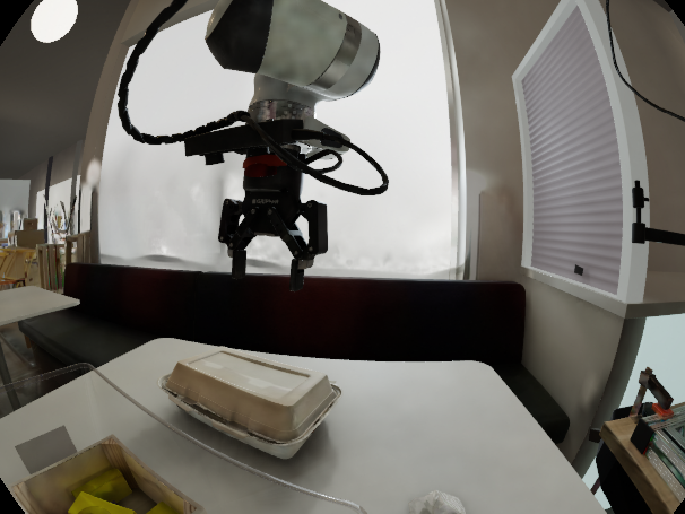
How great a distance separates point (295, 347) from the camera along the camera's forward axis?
1.116m

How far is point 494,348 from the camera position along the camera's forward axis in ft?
3.262

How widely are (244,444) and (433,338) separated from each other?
908 millimetres

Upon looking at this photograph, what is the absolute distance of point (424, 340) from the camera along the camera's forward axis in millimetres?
1046

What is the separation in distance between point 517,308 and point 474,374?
727 mm

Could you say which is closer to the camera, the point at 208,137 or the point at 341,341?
the point at 208,137

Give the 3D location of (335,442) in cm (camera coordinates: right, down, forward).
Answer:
(-1.0, 22.6, 29.4)

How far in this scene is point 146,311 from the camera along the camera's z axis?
124.9 cm

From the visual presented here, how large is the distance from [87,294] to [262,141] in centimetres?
203.6

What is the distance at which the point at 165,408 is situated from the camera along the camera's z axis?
31.6 cm

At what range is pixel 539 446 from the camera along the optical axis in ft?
0.765

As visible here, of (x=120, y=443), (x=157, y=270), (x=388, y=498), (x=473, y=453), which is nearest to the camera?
(x=120, y=443)

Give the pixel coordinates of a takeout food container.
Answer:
[256,390]

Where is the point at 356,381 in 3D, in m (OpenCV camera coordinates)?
(0.024, 0.214, 0.454)

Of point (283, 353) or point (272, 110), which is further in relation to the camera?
point (283, 353)

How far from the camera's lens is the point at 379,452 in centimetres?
27.4

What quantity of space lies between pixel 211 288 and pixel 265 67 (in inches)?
46.18

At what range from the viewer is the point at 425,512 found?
17.3 cm
